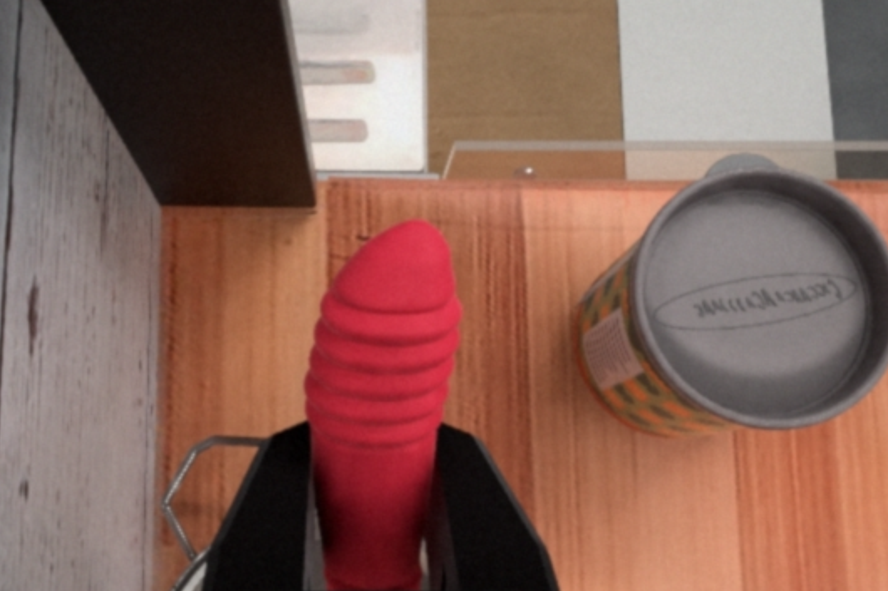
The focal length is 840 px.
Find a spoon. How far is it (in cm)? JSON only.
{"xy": [392, 313], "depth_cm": 11.8}
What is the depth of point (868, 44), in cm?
108.6
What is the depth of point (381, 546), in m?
0.146
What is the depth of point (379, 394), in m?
0.124
